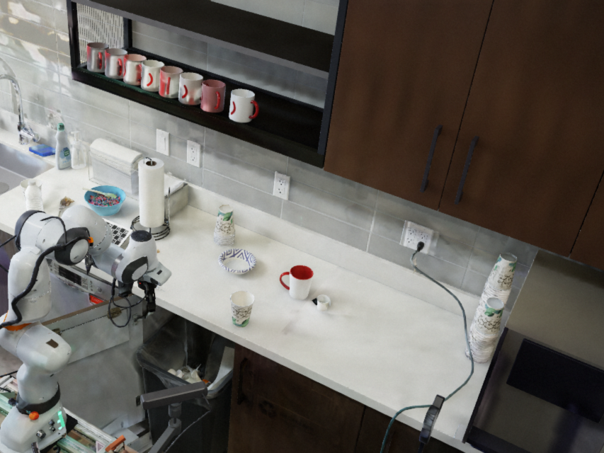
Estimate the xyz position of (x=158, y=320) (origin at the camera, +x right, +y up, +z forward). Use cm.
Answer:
(-59.8, -39.5, 288.6)

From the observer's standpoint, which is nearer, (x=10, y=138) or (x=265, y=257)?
(x=265, y=257)

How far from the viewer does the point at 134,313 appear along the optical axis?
2694mm

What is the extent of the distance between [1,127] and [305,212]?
1.75m

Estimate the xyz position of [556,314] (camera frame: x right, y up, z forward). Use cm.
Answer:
(75.3, -26.1, 206.6)

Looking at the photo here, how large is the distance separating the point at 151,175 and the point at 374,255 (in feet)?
3.09

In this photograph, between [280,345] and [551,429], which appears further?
[280,345]

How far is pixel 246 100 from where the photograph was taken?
7.729 ft

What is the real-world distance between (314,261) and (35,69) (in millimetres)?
1610

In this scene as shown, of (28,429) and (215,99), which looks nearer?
(28,429)

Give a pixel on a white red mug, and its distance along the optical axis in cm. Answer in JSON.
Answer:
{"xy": [299, 284], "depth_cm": 261.2}

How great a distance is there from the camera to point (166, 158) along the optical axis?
3.08m

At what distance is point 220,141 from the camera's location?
2.89m

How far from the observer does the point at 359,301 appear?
269.6cm

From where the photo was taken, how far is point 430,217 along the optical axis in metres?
2.58

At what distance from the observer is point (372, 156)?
7.176 ft

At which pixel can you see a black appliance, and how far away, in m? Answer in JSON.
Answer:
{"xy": [535, 382], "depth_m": 2.012}

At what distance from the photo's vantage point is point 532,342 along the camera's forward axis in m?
1.96

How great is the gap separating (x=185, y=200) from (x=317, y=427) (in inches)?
46.48
